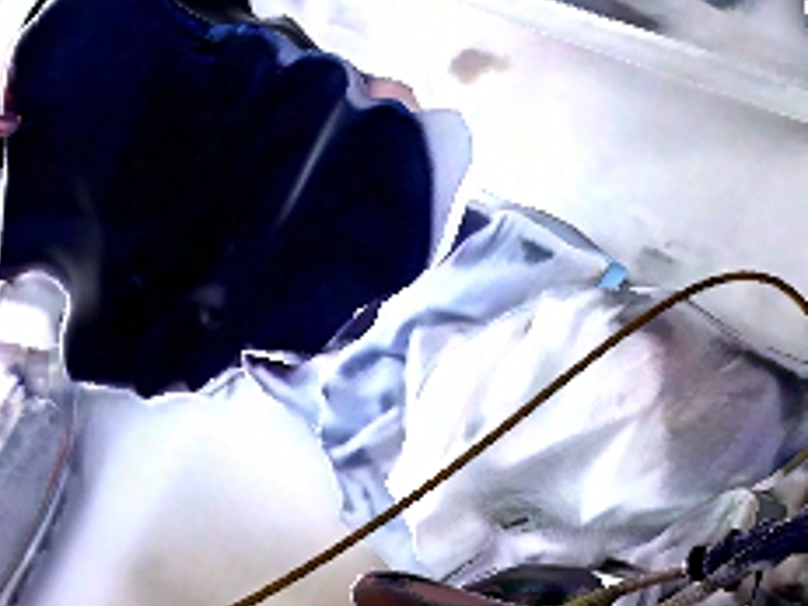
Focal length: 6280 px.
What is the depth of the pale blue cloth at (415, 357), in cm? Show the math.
Physical size ≈ 22.7 cm
Edges: (315, 430), (585, 235)
Apparent size = sqrt((585 - 315)^2 + (430 - 235)^2) = 333 px
Depth = focal length * physical size / apparent size = 6280 * 22.7 / 333 = 428.1 cm
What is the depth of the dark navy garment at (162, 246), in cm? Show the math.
Physical size ≈ 29.1 cm
Edges: (79, 381), (300, 27)
Apparent size = sqrt((300 - 79)^2 + (381 - 27)^2) = 417 px
Depth = focal length * physical size / apparent size = 6280 * 29.1 / 417 = 438.2 cm
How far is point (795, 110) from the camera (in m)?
4.058
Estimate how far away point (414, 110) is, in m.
4.277
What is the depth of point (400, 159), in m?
4.273
